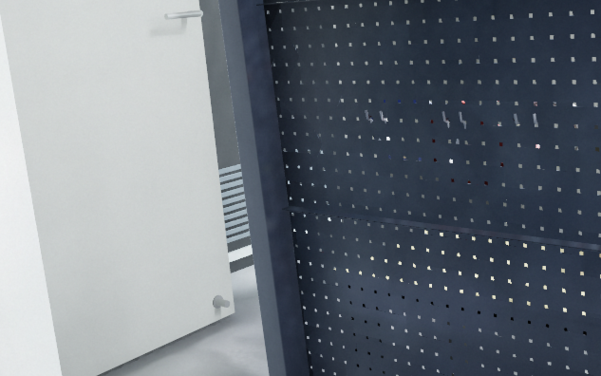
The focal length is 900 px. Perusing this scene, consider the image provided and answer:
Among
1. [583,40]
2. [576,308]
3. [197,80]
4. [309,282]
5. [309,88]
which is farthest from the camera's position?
[197,80]

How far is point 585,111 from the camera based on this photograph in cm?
93.9

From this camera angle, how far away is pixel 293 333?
133.1 cm

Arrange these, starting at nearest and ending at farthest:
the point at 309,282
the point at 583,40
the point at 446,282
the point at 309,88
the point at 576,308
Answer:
1. the point at 583,40
2. the point at 576,308
3. the point at 446,282
4. the point at 309,88
5. the point at 309,282

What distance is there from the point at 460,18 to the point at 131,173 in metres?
1.790

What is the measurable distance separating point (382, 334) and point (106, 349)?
5.215 feet

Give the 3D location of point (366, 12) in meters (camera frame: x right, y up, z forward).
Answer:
(0.082, 0.219, 1.119)

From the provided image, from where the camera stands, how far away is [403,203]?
1152 millimetres

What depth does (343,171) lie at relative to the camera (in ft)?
3.981

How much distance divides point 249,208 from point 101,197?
1.396 m

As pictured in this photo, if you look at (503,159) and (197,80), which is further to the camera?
(197,80)

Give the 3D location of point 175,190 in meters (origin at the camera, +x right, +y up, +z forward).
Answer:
(-0.384, -0.007, 2.800)

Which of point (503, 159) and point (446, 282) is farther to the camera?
point (446, 282)

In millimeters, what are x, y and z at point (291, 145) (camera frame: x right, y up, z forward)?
(-12, 60, 1272)

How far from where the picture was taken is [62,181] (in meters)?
2.502

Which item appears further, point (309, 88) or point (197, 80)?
point (197, 80)

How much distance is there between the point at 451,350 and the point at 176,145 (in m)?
1.764

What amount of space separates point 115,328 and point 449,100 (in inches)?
72.22

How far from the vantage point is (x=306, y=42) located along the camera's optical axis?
3.950 feet

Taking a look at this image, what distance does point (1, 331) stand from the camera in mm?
1750

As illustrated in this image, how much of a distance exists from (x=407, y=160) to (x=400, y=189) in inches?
1.66

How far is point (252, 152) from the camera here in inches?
49.55

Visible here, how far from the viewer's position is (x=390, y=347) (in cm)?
123.1
